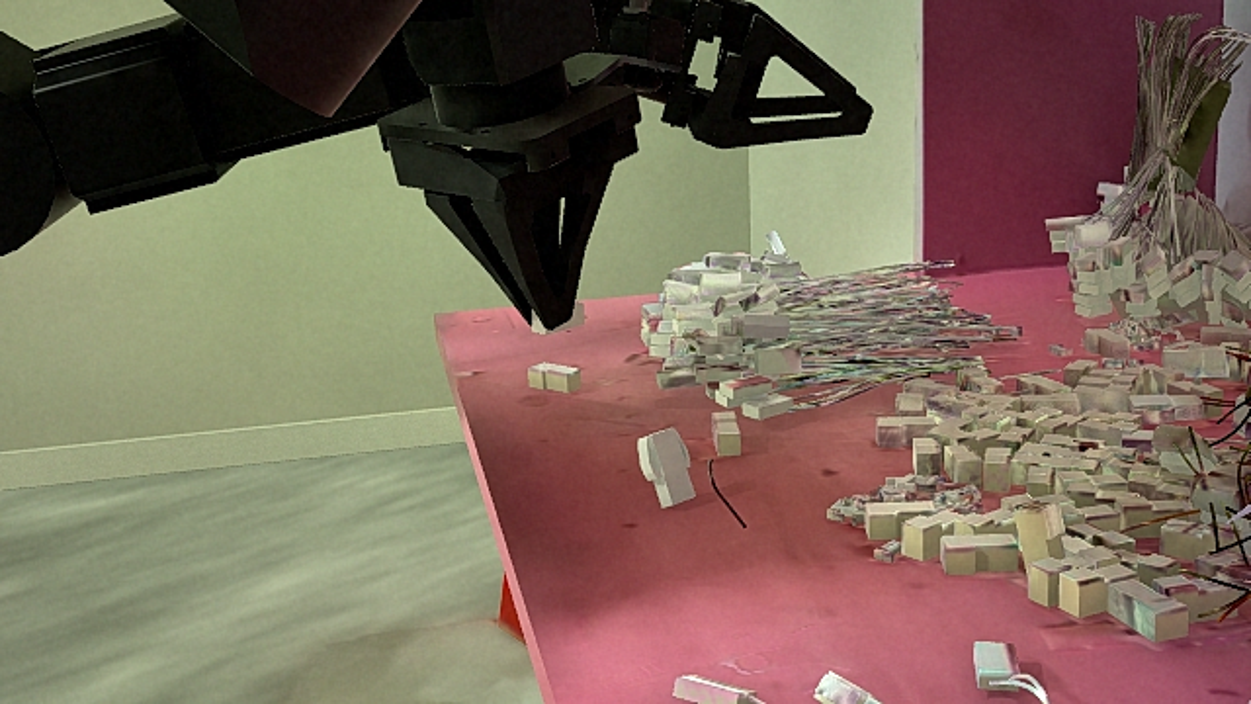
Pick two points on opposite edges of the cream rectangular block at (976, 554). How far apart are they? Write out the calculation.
Physical size ≈ 2.6 cm
Endpoints: (940, 554), (1018, 554)
Size in pixels = 1018 - 940 = 78 px
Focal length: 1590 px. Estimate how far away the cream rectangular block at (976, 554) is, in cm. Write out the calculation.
Distance from the camera = focal length * physical size / size in pixels = 1590 * 2.6 / 78 = 53.0 cm
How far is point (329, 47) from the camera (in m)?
0.329
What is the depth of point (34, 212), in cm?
85.6
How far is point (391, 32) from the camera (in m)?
0.349
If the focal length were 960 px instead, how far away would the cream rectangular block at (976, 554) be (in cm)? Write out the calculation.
Distance from the camera = focal length * physical size / size in pixels = 960 * 2.6 / 78 = 32.0 cm
